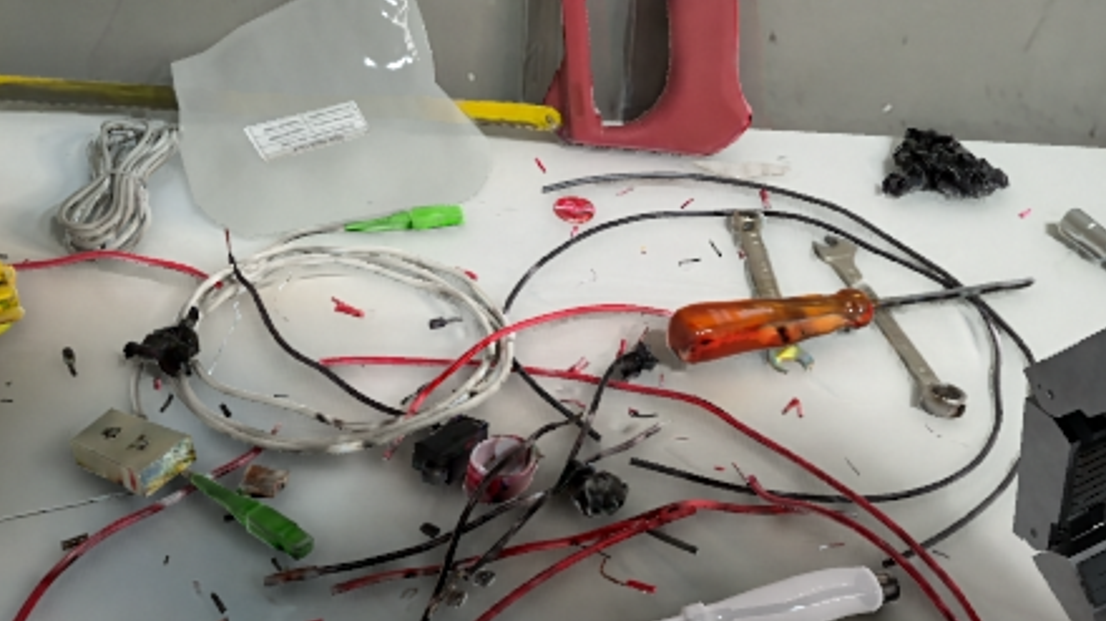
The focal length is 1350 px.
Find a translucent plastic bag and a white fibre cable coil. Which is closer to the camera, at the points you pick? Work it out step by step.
Translucent plastic bag: pixel (262, 162), depth ~ 65.9 cm
White fibre cable coil: pixel (310, 446), depth ~ 51.1 cm
Depths: 51.1 < 65.9
Closer to the camera: white fibre cable coil
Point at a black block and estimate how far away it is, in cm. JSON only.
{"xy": [463, 438], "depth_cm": 51.6}
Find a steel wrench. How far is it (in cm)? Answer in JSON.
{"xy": [933, 403], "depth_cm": 57.4}
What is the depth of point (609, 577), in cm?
48.7
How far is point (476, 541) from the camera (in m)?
0.495
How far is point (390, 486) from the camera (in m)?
0.513
